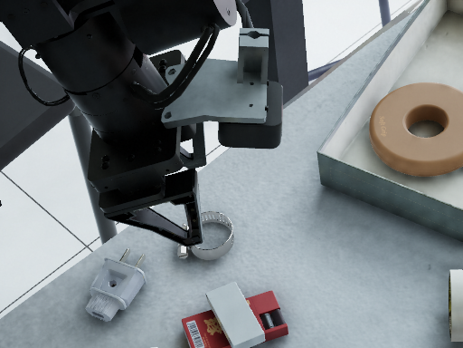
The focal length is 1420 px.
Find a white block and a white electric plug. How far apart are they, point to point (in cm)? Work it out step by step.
White block: pixel (225, 306), depth ≈ 100.3 cm
White electric plug: pixel (108, 287), depth ≈ 103.1 cm
Gap in the image plane ≈ 8.6 cm
Depth gap = 103.1 - 100.3 = 2.8 cm
Distance = √(gap in the image plane² + depth gap²) = √(8.6² + 2.8²) = 9.0 cm
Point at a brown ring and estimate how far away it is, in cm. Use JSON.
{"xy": [400, 140], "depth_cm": 108.6}
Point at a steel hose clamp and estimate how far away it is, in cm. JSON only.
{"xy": [219, 249], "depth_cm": 105.2}
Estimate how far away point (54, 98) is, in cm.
134.9
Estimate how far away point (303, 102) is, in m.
1.15
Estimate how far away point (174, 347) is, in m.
1.01
